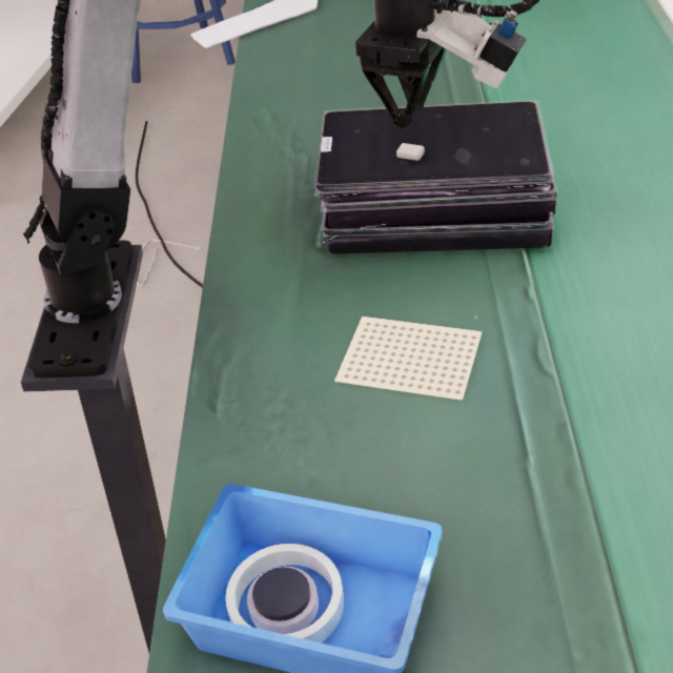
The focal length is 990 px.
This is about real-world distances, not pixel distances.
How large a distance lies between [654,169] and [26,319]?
1.45m

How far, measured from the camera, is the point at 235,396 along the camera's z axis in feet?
3.02

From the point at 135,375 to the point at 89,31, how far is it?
127.8cm

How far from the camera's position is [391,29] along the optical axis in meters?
0.93

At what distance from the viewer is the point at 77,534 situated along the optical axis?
5.632ft

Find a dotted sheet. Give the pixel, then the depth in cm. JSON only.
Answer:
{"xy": [432, 347], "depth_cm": 94.5}

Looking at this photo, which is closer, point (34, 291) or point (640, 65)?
point (640, 65)

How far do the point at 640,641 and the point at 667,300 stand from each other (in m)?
0.40

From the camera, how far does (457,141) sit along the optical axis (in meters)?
1.06

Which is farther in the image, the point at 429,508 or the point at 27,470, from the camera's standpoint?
the point at 27,470

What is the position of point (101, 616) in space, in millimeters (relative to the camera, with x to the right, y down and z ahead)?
(-376, 448, 1591)

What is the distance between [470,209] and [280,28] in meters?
0.64

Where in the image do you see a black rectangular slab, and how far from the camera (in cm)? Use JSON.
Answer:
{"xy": [372, 158], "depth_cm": 105.1}

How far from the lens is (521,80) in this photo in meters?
1.35

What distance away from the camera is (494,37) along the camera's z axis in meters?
0.91

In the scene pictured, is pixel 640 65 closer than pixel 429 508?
No

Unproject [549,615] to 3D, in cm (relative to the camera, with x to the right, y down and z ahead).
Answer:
(15.4, 20.2, 71.9)

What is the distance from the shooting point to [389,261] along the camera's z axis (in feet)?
3.47

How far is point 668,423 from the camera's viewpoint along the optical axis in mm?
864

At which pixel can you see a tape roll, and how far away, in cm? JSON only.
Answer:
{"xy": [265, 562], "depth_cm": 76.0}
